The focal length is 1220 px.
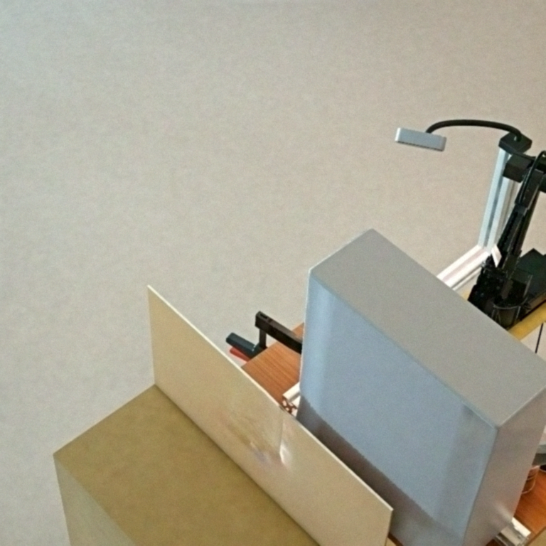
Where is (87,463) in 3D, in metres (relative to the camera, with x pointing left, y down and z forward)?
(0.359, 0.369, 2.359)

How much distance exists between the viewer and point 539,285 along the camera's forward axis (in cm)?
234.8

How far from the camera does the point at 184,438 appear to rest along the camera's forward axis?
240.2cm

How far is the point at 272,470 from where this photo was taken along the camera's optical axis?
2.252m

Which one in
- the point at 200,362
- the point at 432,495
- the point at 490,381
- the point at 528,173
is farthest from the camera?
the point at 200,362

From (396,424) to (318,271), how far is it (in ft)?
0.879

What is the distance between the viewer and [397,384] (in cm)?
182.5

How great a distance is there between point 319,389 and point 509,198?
2.099 feet

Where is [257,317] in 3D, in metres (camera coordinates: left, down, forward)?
(0.029, 0.085, 2.326)

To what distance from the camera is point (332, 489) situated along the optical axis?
209.2 cm

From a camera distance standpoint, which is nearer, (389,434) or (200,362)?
(389,434)

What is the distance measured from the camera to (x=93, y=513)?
7.750 ft

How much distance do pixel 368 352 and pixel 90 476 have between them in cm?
75.2

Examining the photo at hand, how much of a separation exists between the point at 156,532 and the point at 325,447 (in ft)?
1.401

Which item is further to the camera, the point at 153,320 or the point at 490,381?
the point at 153,320

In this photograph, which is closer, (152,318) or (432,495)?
(432,495)

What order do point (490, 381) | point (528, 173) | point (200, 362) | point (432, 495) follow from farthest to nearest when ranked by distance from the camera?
point (200, 362)
point (528, 173)
point (432, 495)
point (490, 381)

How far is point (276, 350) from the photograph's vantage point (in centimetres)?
236.4

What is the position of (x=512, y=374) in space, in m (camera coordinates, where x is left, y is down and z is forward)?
(-0.342, 0.145, 1.739)

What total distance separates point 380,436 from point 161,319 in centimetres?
54.2

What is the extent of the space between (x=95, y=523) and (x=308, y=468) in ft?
1.679

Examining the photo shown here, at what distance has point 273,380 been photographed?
2.316 m

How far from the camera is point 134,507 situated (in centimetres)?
229.8
